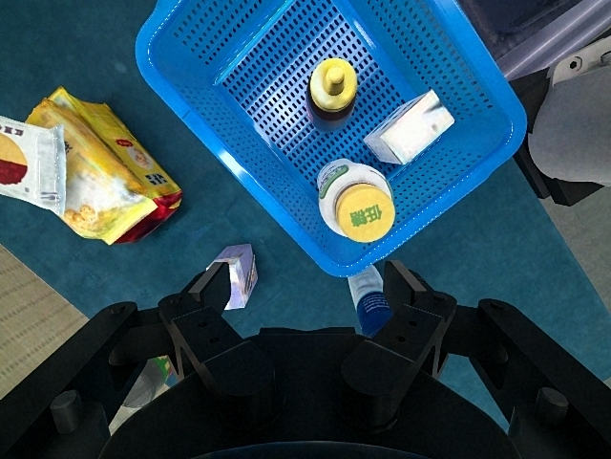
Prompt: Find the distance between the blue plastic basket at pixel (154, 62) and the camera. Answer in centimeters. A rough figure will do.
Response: It's about 27 cm away.

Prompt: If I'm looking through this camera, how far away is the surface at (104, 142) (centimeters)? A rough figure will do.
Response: Maybe 33 cm.

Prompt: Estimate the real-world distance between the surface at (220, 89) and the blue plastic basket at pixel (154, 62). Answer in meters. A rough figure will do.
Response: Somewhere around 0.10 m.

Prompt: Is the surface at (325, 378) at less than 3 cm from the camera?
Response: No.

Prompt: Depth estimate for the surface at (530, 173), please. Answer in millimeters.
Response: I'd estimate 386 mm.

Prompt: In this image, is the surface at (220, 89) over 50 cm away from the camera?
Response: No.

